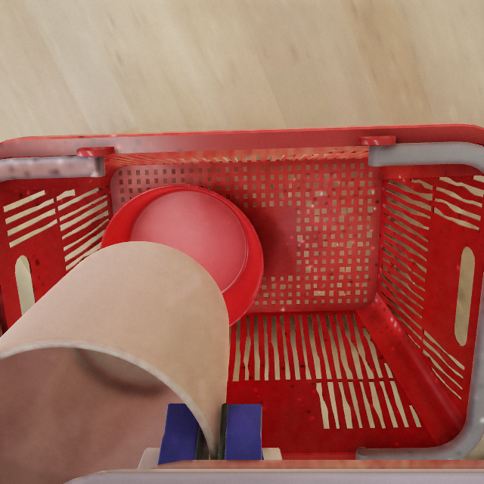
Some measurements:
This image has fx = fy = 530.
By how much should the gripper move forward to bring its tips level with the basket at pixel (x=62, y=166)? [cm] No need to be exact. 11
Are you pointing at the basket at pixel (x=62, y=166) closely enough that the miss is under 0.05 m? No.
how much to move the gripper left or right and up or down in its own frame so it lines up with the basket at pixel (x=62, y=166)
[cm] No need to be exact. left 8 / up 6
